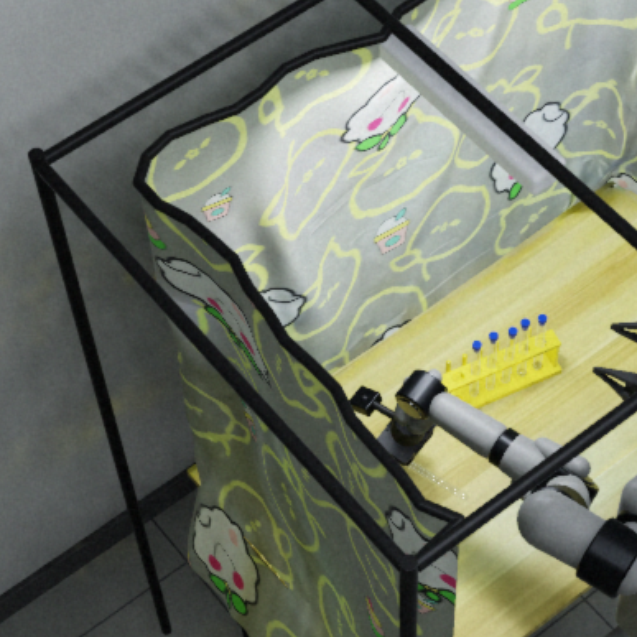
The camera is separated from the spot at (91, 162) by 2.9 meters.
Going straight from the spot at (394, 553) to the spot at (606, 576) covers 0.4 meters.
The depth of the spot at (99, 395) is 2.8 meters.
